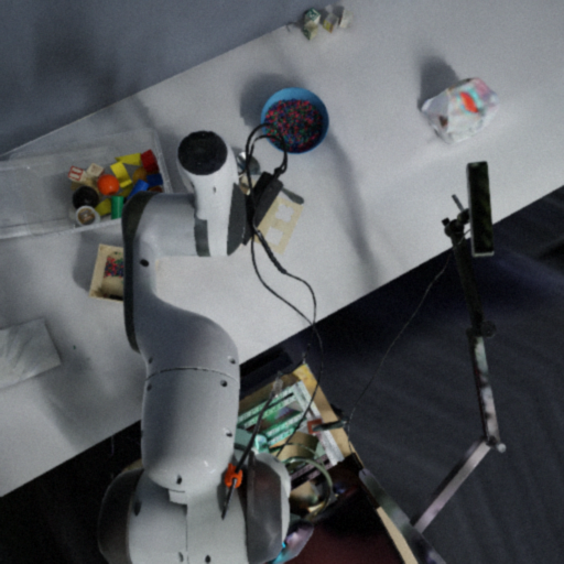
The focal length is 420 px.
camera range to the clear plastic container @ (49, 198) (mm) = 1060
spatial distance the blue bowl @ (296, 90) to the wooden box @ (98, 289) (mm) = 712
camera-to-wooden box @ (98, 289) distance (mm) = 1051
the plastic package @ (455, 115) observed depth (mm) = 1109
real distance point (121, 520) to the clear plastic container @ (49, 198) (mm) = 867
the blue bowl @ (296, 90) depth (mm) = 1092
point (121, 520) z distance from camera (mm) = 453
